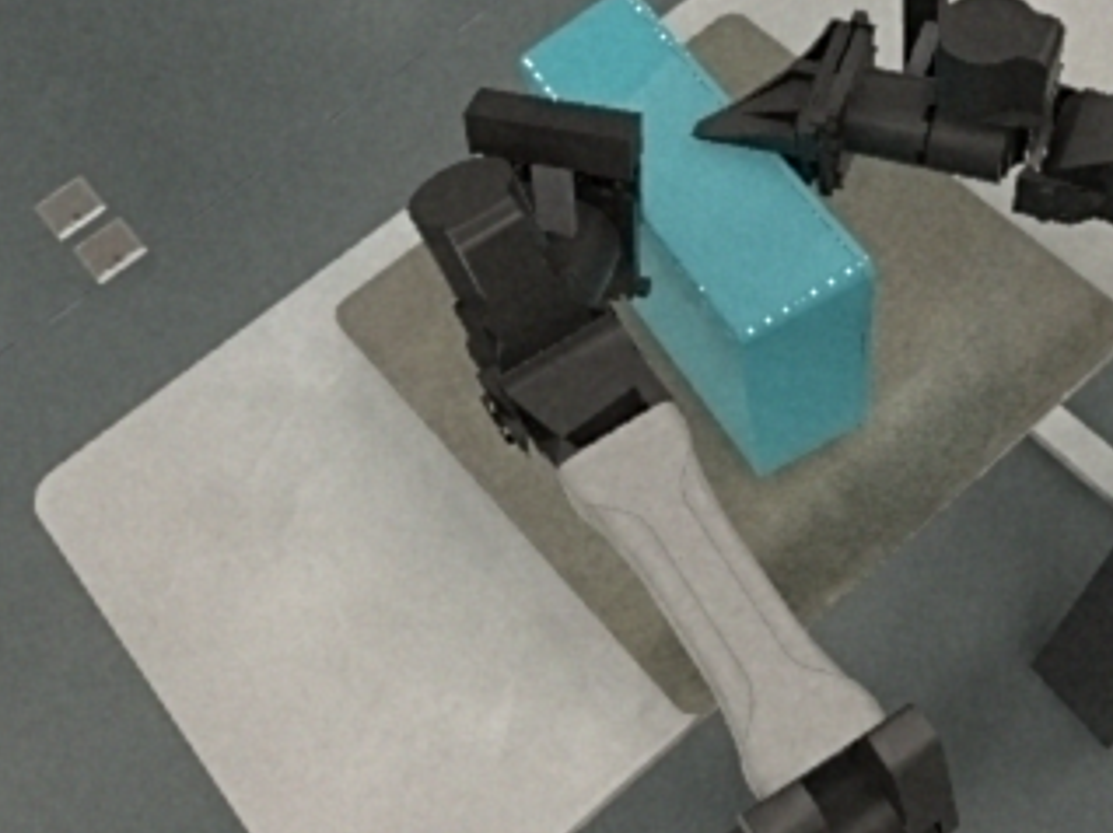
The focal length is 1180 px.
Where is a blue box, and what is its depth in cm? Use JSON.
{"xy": [768, 376], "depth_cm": 80.1}
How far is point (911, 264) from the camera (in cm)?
102.2
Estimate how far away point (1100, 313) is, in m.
0.983
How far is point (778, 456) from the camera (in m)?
0.923
